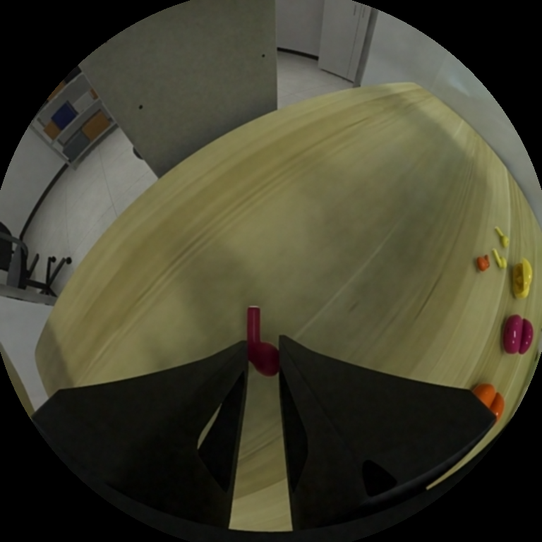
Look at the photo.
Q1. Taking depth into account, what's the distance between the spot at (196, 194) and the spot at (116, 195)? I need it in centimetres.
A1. 152.7 centimetres

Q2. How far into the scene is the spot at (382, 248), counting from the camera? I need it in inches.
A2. 5.2 inches

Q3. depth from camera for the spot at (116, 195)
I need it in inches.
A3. 42.0 inches

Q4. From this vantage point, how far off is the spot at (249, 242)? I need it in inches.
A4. 5.4 inches

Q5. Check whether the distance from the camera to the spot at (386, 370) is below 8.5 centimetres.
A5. no

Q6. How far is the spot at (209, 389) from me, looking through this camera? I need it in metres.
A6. 0.033 metres

